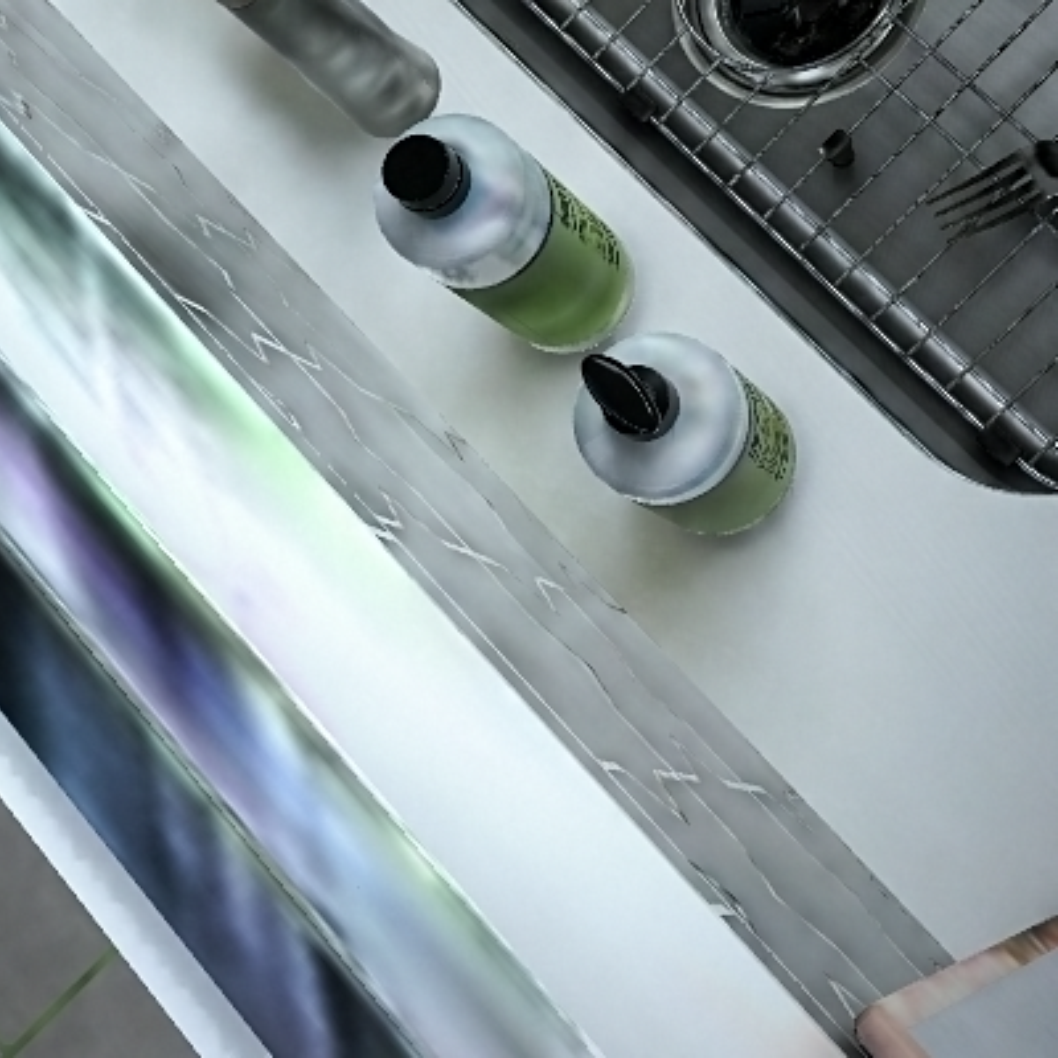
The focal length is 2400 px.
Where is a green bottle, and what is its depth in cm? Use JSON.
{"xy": [694, 477], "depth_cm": 91.9}
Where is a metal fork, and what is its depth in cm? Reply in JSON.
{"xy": [1043, 152], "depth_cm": 120.1}
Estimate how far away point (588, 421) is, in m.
0.935
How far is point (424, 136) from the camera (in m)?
0.890
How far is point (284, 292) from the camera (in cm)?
101.7
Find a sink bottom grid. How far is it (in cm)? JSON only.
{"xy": [644, 109], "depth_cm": 130.2}
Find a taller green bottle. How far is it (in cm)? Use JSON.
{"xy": [548, 265], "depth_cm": 95.8}
